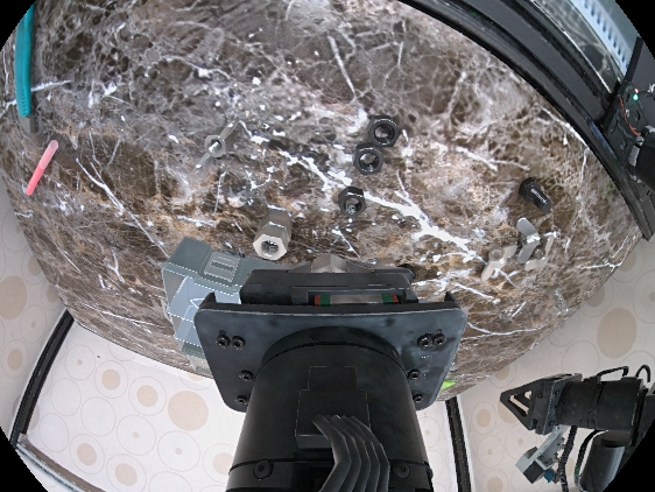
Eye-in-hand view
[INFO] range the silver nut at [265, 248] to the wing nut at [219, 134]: 9.4 cm
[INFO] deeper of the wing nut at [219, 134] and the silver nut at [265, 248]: the silver nut
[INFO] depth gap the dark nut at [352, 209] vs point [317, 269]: 2.9 cm
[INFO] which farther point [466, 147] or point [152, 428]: point [152, 428]
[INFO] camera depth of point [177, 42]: 11.9 cm
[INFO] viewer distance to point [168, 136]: 16.8 cm
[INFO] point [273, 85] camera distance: 14.8 cm
